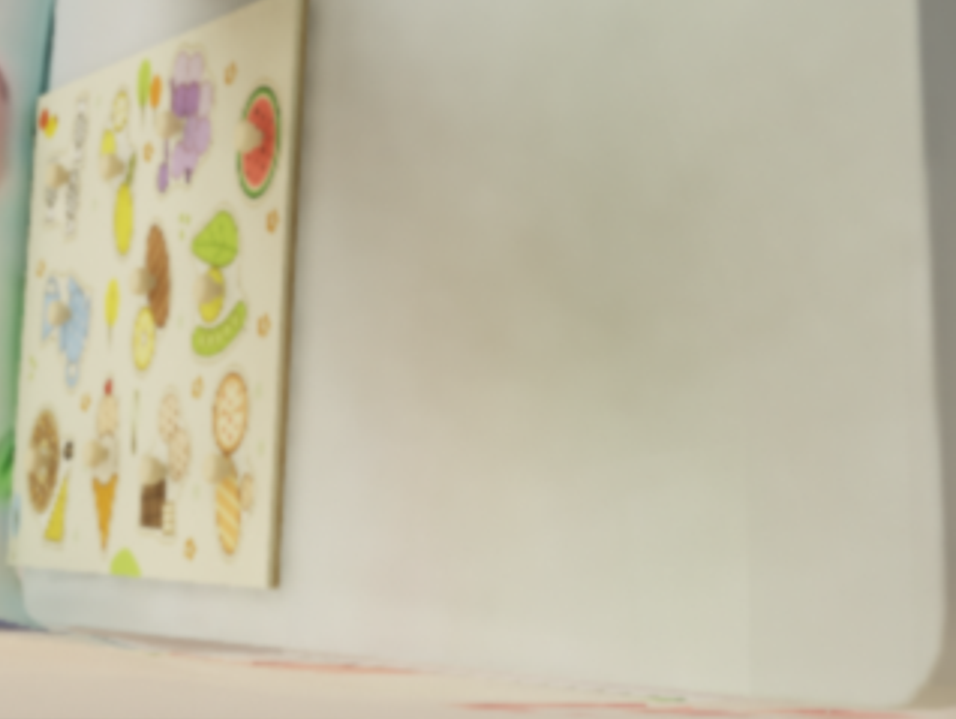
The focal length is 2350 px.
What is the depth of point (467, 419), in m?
0.733
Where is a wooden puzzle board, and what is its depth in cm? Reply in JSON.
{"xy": [245, 61], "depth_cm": 90.3}
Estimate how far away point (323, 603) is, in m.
0.808
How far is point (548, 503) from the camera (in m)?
0.685
